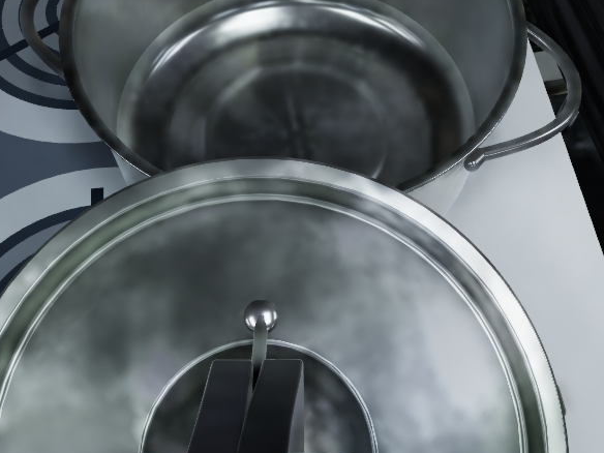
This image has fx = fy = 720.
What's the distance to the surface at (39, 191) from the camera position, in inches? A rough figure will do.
9 inches, roughly.
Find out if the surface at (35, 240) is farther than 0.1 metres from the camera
Yes.
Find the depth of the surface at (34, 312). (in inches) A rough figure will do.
Estimated at 6 inches.
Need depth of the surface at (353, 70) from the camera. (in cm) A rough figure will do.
The surface at (353, 70) sits about 25 centimetres away.
